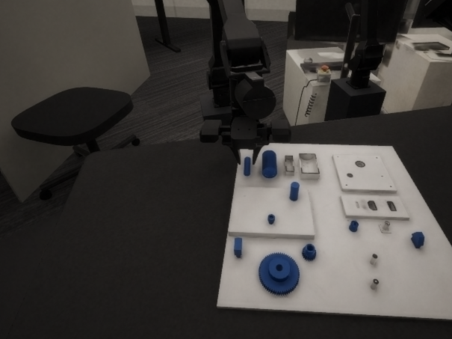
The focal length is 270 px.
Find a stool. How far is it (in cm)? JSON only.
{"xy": [48, 123], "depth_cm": 127.4}
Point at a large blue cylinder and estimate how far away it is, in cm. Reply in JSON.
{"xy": [268, 173], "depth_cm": 57.6}
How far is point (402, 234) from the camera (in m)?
0.471
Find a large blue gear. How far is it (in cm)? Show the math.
Position in the image: (276, 273)
Endpoints: (279, 253), (279, 295)
Size in pixels = 295 − 253 = 42 px
Real size ≈ 6.1 cm
Distance = focal length × real size ÷ size in pixels = 270 × 6.1 ÷ 42 = 39.2 cm
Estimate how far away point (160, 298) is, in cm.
39.5
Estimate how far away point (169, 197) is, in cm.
55.3
